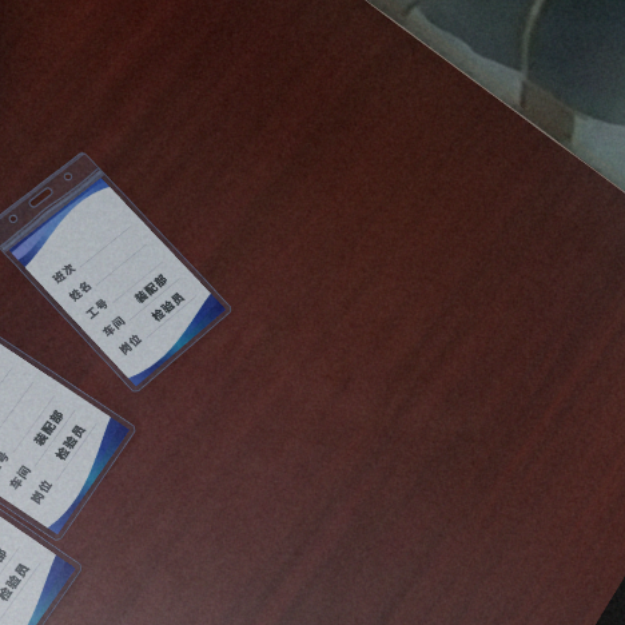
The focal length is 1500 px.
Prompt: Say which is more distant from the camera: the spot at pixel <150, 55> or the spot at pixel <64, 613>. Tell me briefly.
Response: The spot at pixel <150, 55> is further away.

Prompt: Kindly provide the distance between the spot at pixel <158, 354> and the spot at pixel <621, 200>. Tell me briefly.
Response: My estimate is 284 millimeters.

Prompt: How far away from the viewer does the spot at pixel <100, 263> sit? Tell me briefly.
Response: It's 773 millimeters away.

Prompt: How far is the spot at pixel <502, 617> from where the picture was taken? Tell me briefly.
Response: About 761 millimeters.

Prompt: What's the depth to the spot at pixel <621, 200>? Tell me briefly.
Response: I'd say 859 millimeters.

